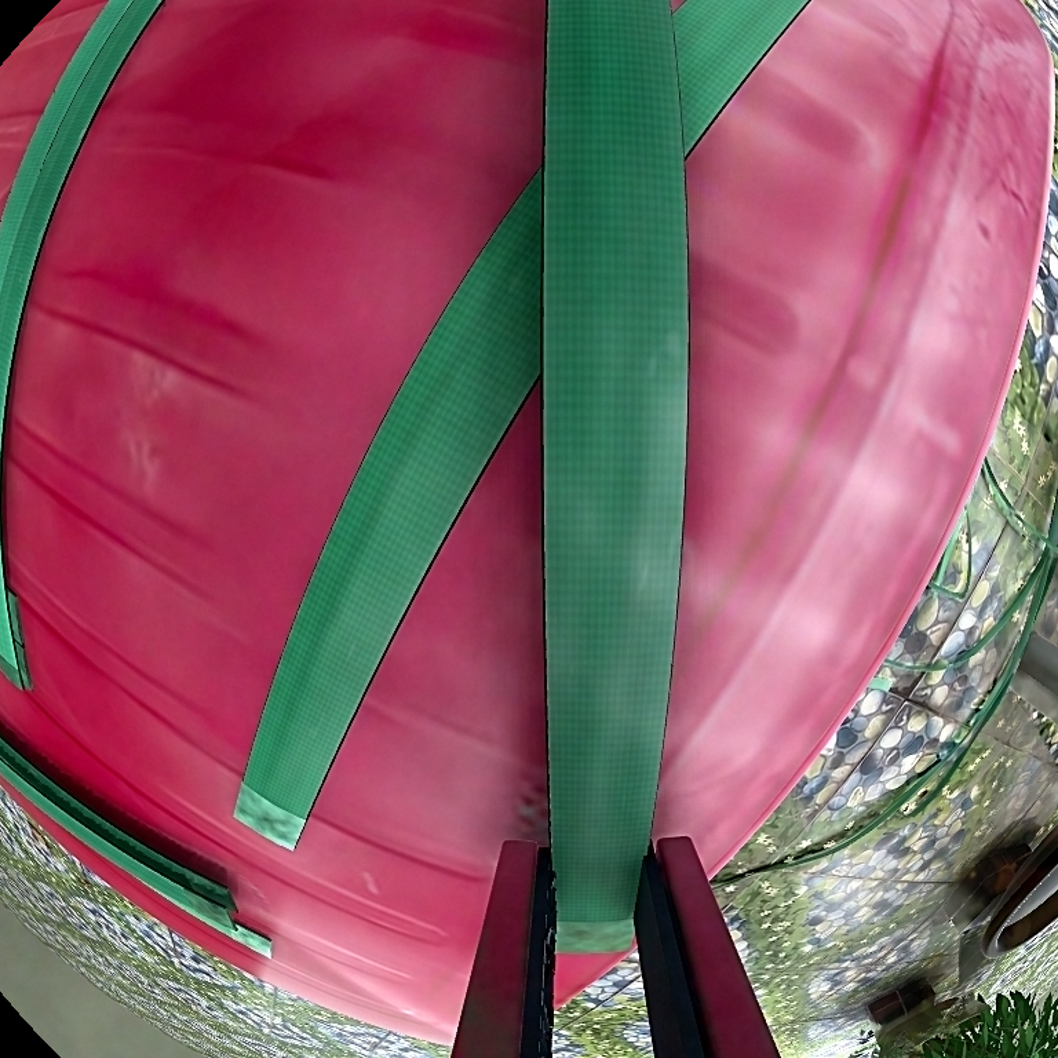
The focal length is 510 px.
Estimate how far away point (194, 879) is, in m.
0.084
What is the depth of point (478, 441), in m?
0.064
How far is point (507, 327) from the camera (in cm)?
6.0
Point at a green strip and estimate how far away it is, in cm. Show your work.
Location: (609, 590)
Opposite edges: (541, 476), (686, 476)
Apparent span = 686 - 541 = 145 px
Actual span ≈ 1.6 cm
Distance from the camera = focal length * actual span / apparent span = 510 * 1.6 / 145 = 5.6 cm
